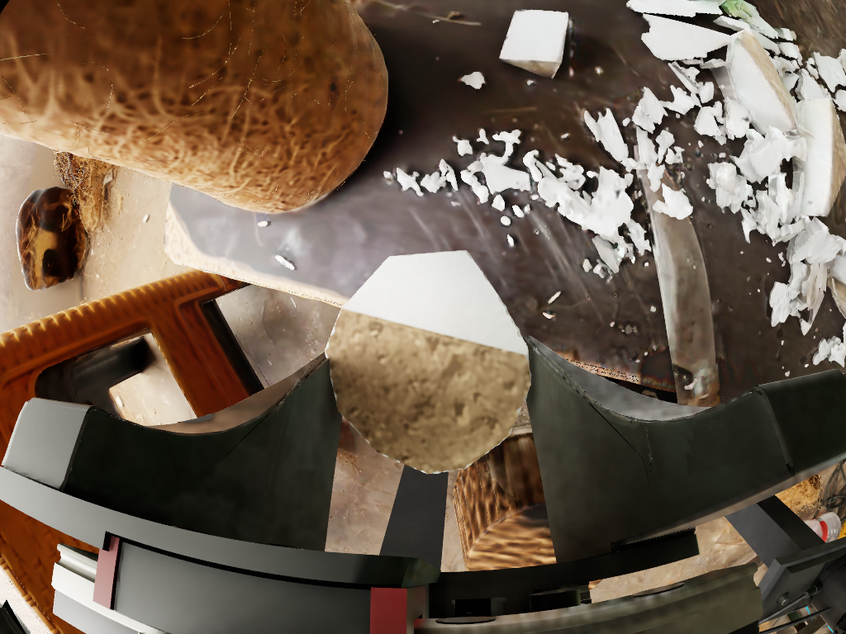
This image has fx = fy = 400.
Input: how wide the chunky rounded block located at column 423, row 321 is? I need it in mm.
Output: 64 millimetres.
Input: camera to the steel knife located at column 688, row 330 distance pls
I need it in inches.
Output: 7.3 inches.
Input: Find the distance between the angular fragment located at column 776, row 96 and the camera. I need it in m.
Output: 0.126 metres.
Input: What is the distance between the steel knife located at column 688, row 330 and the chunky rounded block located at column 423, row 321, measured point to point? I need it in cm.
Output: 15.9 centimetres.
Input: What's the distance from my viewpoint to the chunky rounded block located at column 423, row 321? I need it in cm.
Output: 12.6 centimetres.
